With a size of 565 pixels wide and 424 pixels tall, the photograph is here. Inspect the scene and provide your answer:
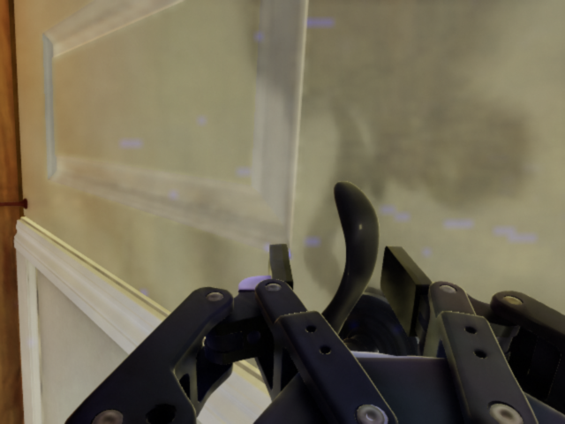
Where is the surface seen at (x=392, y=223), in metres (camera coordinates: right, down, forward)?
(0.062, 0.006, 0.214)

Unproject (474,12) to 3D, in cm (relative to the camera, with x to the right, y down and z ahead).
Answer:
(9.0, -9.4, 17.7)

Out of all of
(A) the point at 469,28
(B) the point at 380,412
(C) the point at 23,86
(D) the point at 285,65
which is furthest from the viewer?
(C) the point at 23,86

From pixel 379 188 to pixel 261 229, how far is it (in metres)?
0.116

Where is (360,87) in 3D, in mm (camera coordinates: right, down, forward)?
(46, -73, 223)

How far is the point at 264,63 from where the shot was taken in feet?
0.929

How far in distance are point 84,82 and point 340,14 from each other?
1.460ft

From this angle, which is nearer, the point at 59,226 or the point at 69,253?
the point at 69,253

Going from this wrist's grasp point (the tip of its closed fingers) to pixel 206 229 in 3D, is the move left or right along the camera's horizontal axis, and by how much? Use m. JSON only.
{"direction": "left", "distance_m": 0.094}

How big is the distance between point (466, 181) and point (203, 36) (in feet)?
0.837

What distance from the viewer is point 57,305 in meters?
0.690

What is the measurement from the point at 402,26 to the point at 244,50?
0.132 m

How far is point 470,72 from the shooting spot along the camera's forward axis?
18.0cm

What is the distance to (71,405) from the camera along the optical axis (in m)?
0.674

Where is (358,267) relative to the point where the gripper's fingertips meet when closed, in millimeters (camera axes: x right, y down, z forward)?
(11, 1, -2)

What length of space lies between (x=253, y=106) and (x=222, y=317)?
0.212m

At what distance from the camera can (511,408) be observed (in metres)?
0.071

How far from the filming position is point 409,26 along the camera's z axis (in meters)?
0.200

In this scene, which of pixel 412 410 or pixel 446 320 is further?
pixel 446 320

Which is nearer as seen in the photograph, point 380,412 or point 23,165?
point 380,412

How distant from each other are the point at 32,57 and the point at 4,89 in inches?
6.04

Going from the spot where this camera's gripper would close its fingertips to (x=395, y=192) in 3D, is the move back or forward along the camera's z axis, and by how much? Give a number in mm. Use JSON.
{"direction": "forward", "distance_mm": 41}

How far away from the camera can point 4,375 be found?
88.7 cm

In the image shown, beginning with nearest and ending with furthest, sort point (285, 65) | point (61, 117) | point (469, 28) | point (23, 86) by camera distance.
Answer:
point (469, 28)
point (285, 65)
point (61, 117)
point (23, 86)

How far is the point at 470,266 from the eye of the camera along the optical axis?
18.6cm

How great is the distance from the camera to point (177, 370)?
0.088 meters

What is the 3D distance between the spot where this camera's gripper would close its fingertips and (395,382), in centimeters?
8.6
